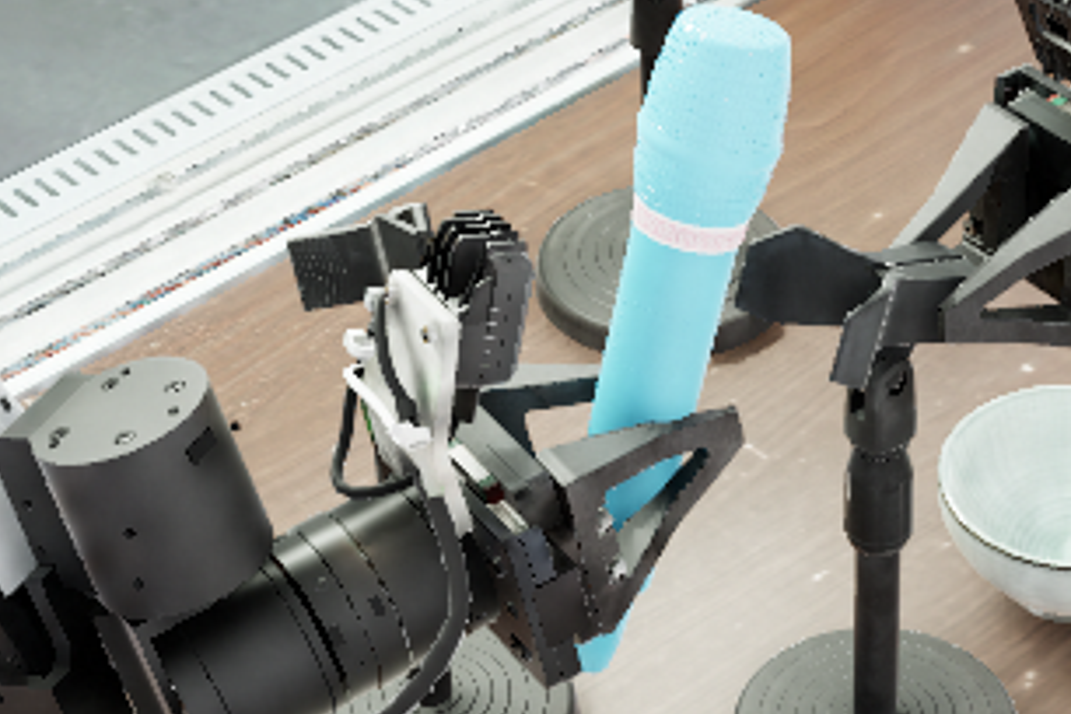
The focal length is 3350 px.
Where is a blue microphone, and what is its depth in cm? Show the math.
Pixel: (684, 190)
Endpoints: (663, 419), (728, 7)
Span in pixels = √((728 − 663)² + (419 − 7)²) = 417 px
Physical span ≈ 13.6 cm
Depth = focal length × physical span ÷ span in pixels = 3350 × 13.6 ÷ 417 = 109.3 cm
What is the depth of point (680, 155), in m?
1.031
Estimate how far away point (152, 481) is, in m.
0.982
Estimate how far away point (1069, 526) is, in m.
1.357
